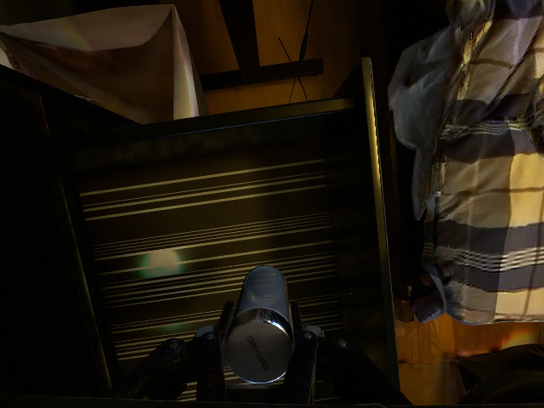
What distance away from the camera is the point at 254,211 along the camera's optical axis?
362mm

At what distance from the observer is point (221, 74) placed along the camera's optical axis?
101.0 cm

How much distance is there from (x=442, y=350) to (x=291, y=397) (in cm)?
162.3

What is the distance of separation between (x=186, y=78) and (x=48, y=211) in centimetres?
54.4

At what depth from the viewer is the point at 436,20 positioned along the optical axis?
677mm

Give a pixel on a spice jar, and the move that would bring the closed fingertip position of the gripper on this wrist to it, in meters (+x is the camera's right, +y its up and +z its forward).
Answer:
(255, 288), offset (-0.005, 0.017, 0.001)

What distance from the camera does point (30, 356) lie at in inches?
5.45

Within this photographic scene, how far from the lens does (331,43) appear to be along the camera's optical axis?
1.071m

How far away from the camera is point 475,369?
1116 mm

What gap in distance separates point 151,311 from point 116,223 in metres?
0.151

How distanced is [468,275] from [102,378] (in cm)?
71.7

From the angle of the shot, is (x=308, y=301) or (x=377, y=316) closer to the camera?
(x=377, y=316)

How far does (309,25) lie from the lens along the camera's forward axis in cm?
106.2

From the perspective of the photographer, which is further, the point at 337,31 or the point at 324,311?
the point at 337,31

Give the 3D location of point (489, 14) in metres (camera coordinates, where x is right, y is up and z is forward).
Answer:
(0.454, 0.395, 0.489)

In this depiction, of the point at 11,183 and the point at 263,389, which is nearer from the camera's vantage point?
the point at 263,389

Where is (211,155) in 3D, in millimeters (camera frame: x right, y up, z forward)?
(-91, 72, 352)

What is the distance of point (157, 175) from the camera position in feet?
1.161
